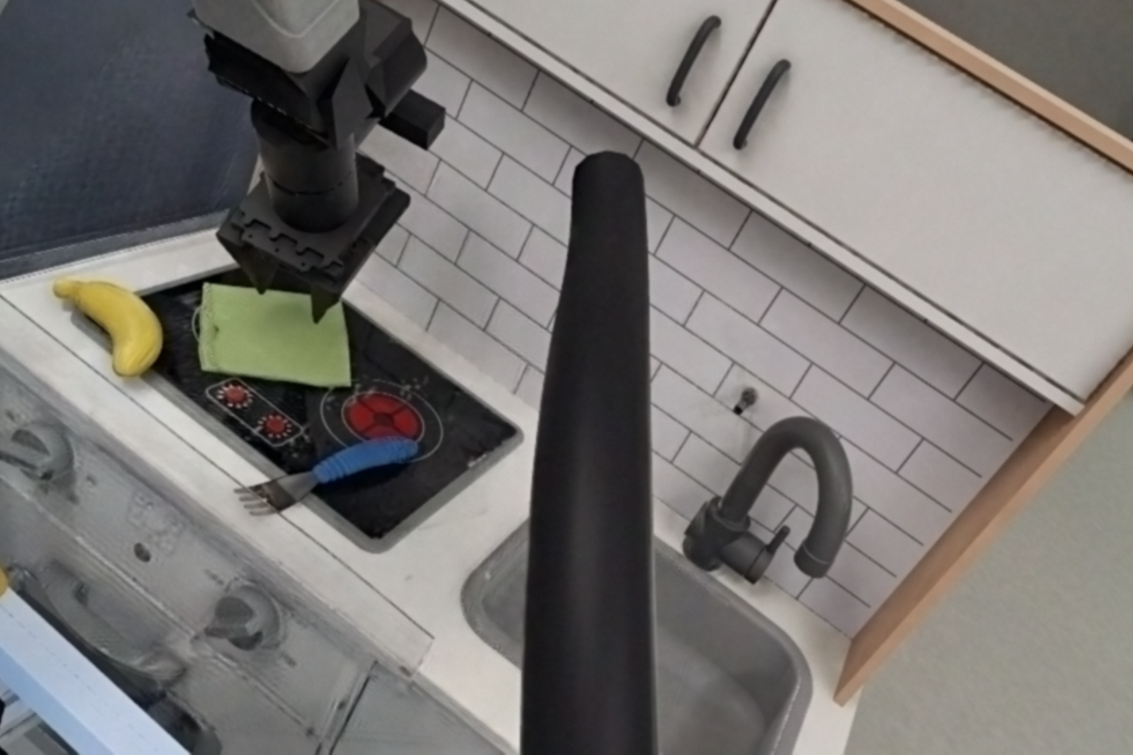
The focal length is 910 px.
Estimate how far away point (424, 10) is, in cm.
71.7
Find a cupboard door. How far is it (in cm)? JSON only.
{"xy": [837, 76], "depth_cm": 55.7}
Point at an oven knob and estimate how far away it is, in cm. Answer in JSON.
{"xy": [254, 624], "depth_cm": 55.7}
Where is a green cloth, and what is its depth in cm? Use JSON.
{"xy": [272, 334], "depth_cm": 69.2}
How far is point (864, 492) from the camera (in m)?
0.701
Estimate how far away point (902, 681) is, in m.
1.808
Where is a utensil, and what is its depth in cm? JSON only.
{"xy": [367, 455], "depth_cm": 62.4}
